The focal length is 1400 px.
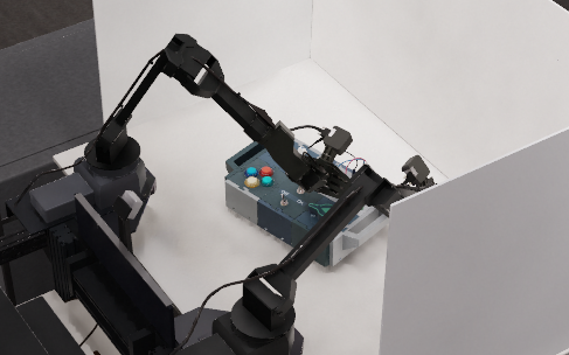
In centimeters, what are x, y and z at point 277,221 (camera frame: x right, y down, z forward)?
(-1.5, 9.6, 306.0)

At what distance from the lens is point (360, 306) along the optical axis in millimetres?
2951

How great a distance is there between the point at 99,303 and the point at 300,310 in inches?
16.65

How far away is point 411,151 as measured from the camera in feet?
10.966

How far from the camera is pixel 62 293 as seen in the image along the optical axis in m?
3.073

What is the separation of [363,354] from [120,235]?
55.0 centimetres

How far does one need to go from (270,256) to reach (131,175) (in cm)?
35.2

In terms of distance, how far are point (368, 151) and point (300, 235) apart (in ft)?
1.324

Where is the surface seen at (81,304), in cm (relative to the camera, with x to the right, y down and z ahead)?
(-44.3, 27.6, 303.6)

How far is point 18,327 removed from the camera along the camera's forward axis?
9.290 ft

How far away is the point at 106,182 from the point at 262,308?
0.559 meters

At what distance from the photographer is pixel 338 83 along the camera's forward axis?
139.63 inches

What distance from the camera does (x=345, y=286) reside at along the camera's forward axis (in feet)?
9.829

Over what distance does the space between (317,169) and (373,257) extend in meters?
0.283

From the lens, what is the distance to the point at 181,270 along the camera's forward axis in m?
3.032

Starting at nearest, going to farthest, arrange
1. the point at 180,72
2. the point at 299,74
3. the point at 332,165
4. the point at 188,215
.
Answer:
the point at 180,72 < the point at 332,165 < the point at 188,215 < the point at 299,74

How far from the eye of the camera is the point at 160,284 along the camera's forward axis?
9.840ft

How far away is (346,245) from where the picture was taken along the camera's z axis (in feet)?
9.869

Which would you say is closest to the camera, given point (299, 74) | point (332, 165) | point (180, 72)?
point (180, 72)

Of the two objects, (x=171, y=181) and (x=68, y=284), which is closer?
(x=68, y=284)

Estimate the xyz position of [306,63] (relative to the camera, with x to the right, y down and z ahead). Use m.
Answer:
(0.057, -0.294, 3.611)

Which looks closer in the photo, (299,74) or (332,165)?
(332,165)

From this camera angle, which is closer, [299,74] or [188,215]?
[188,215]
